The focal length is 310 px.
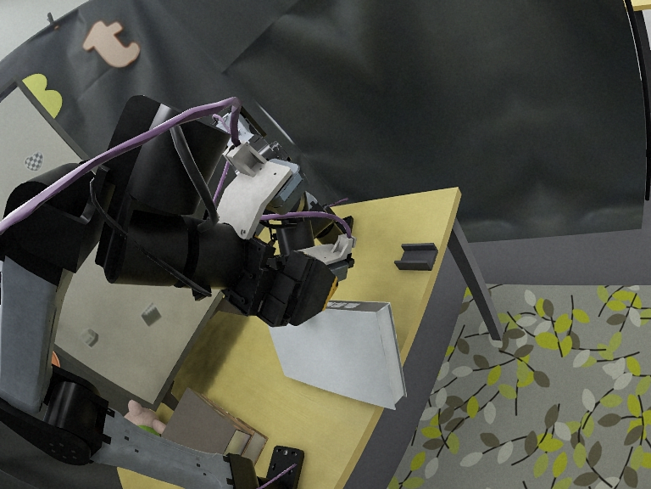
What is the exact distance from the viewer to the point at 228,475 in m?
0.34

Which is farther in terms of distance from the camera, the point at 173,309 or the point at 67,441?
the point at 173,309

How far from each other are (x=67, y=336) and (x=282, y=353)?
0.50 meters

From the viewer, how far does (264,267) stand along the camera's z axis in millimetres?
242

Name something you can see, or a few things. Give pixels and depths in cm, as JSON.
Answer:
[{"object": "white book", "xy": [321, 357], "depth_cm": 50.2}, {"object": "brown book", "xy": [251, 452], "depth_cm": 51.1}, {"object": "dark grey cradle", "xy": [420, 260], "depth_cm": 61.4}]

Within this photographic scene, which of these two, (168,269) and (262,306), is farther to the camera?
(262,306)

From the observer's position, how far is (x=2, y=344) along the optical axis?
0.15 meters

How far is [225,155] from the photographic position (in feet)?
0.84

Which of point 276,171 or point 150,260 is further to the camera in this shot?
point 276,171

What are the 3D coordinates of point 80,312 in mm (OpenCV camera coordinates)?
(-548, 153, 536)

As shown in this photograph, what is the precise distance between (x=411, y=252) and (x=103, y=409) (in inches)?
24.00

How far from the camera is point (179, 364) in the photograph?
0.69 meters

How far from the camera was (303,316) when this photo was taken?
261 mm

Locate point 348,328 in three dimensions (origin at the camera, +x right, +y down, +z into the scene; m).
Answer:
(0.034, 0.121, 0.439)

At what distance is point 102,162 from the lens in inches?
3.76

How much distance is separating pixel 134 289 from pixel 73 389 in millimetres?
432

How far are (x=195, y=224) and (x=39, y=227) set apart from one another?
11.5 cm

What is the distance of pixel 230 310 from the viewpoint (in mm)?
850
